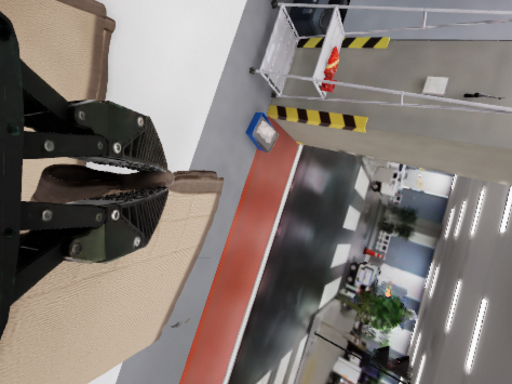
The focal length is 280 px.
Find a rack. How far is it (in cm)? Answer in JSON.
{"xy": [319, 76], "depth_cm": 188.2}
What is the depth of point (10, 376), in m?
0.175
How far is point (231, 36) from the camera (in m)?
0.593
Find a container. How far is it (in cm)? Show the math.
Position in the image: (264, 133)
Opposite edges: (252, 119), (272, 148)
Apparent size = sqrt((272 - 252)**2 + (148 - 119)**2) = 35 px
Physical size ~ 28.7 cm
Distance from the camera = focal length * physical size / apparent size = 280 * 28.7 / 35 = 229.6 cm
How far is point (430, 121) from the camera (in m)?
1.779
